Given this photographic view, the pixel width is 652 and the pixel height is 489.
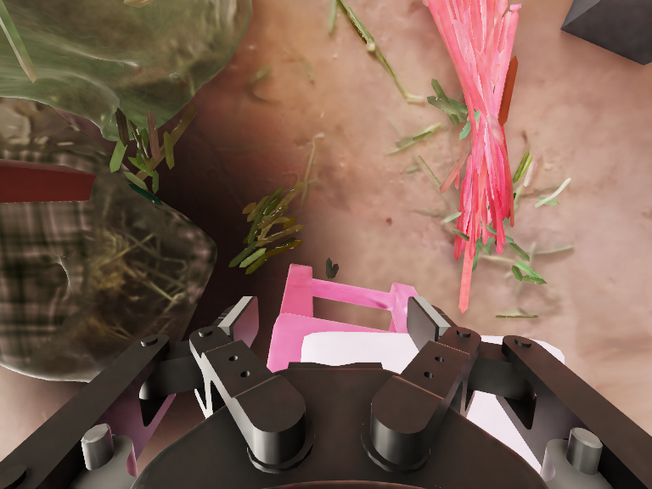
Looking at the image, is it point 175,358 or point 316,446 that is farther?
point 175,358

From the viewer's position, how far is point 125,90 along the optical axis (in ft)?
1.10

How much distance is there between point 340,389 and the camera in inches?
2.83

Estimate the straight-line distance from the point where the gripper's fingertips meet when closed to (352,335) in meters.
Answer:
0.10

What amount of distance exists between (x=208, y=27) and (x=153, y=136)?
0.514 ft

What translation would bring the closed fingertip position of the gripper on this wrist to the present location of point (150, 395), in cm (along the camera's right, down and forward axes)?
(-6.7, 1.7, -6.0)

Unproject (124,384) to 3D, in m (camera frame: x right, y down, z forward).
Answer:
(-0.058, 0.040, 0.073)

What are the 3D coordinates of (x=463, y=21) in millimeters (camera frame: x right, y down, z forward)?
(188, -303, 345)

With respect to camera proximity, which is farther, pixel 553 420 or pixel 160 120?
pixel 160 120

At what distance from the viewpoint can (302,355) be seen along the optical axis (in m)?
0.23

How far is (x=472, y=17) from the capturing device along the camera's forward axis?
0.34 meters

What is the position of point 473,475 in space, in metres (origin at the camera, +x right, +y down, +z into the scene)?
(0.029, 0.045, 0.049)

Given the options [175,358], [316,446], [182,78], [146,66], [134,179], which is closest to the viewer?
[316,446]

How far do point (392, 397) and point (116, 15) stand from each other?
1.193 ft

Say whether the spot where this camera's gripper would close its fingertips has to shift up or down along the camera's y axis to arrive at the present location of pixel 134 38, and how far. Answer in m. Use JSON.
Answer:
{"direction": "up", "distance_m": 0.248}

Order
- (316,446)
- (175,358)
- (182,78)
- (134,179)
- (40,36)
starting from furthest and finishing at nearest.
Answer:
(134,179), (182,78), (40,36), (175,358), (316,446)

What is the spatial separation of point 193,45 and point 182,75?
0.157ft

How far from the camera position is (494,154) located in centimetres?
37.7

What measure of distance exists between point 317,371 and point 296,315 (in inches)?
8.10

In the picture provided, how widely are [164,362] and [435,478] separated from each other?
0.09 m

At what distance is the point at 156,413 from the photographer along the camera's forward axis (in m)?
0.09

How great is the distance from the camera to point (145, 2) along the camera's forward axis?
0.23 m

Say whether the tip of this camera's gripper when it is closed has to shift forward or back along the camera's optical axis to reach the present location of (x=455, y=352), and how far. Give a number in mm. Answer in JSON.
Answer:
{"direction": "back", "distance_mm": 73}

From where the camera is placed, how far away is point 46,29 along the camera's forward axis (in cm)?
22.2

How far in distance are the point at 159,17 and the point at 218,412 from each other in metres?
0.36

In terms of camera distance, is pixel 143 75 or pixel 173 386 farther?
pixel 143 75

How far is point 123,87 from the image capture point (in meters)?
0.33
